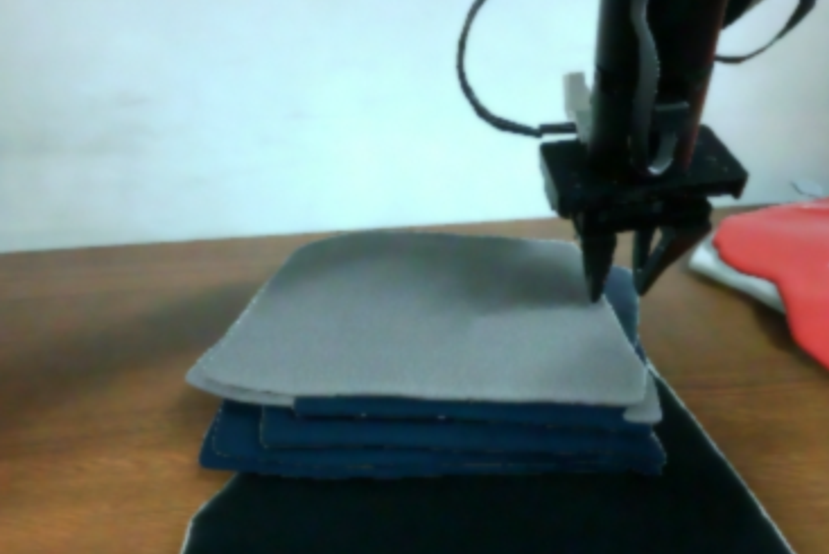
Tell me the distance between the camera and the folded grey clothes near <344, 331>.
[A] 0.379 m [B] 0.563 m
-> [A]
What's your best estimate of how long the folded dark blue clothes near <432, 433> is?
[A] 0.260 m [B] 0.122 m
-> [A]
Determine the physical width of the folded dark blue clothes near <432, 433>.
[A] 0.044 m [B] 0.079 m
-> [A]
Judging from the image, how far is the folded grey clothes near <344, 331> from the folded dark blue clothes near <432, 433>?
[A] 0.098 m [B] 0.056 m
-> [A]
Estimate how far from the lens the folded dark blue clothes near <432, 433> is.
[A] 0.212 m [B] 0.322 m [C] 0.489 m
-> [B]
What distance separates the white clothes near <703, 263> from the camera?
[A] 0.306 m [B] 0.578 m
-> [B]
